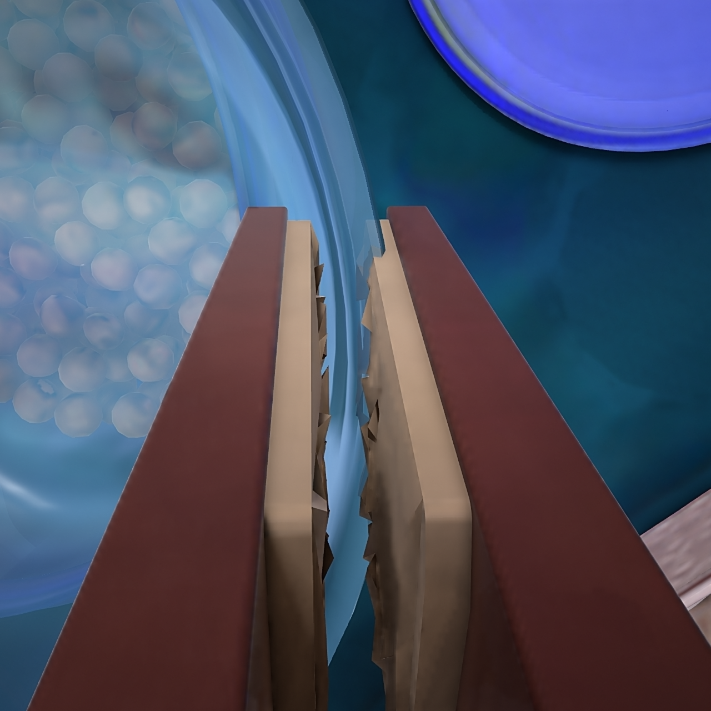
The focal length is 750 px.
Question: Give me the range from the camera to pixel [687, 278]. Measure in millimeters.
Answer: 314 millimeters

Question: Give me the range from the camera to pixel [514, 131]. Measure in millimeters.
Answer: 312 millimeters

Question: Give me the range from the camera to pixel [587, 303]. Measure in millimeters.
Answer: 325 millimeters

